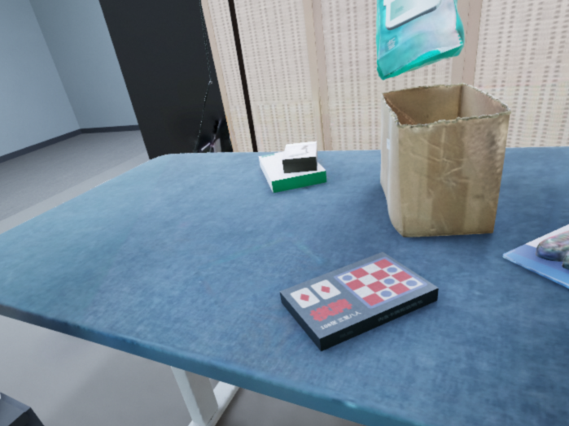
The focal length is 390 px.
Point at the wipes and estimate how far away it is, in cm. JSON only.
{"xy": [421, 15], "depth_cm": 44.0}
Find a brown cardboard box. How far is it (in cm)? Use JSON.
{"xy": [451, 195], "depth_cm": 49.9}
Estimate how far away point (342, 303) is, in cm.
41.7
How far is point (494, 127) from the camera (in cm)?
44.3
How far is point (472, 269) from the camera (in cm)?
46.3
